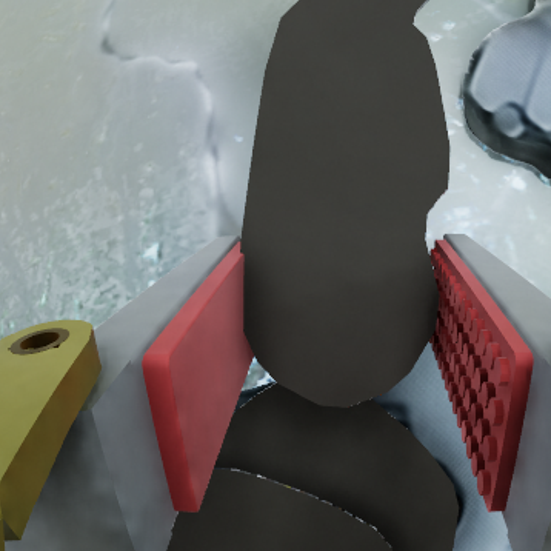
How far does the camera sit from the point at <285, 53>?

Its depth is about 10 cm.

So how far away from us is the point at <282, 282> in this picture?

Close to 9 cm.

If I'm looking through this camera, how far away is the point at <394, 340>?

9 cm or so.

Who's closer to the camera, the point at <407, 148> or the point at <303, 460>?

The nearer one is the point at <407, 148>.

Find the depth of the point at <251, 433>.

About 14 cm.

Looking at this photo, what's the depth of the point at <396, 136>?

Its depth is about 10 cm.

